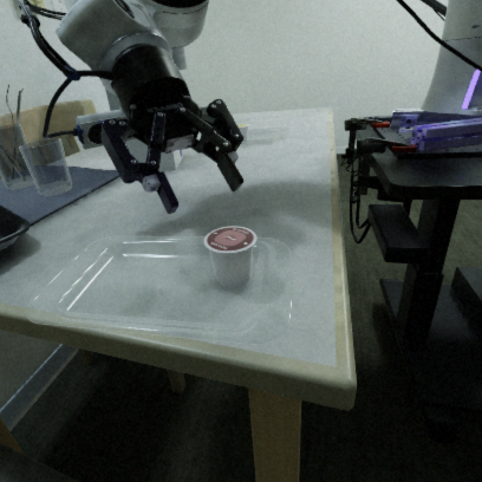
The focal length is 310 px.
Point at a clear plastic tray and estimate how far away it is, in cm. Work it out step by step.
Pixel: (139, 281)
Edges: (42, 287), (293, 291)
Apparent size = √((293 − 42)² + (291 − 287)²) = 251 px
True size ≈ 24.1 cm
Depth = focal length × true size ÷ apparent size = 310 × 24.1 ÷ 251 = 29.8 cm
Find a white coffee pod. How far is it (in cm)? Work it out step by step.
Pixel: (234, 258)
Edges: (223, 285), (232, 225)
Apparent size = √((232 − 223)² + (285 − 225)²) = 61 px
True size ≈ 6.0 cm
Depth = focal length × true size ÷ apparent size = 310 × 6.0 ÷ 61 = 30.5 cm
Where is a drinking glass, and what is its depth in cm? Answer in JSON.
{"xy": [53, 162], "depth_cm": 59.8}
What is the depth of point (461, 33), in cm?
62.4
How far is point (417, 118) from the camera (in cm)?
81.8
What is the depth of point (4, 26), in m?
0.92
